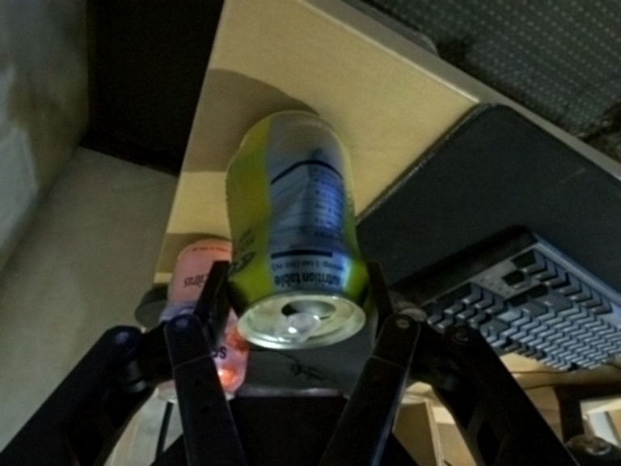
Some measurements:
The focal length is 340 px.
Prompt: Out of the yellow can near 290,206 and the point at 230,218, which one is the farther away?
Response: I'd go with the point at 230,218.

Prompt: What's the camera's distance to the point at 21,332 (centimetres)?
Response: That's 73.0 centimetres.

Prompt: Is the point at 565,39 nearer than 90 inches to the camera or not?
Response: Yes.

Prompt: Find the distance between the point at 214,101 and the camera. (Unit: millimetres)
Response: Roughly 192 millimetres.

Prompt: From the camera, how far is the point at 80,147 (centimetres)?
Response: The point at 80,147 sits about 102.8 centimetres away.

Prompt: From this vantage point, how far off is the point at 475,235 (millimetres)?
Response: It's 285 millimetres away.

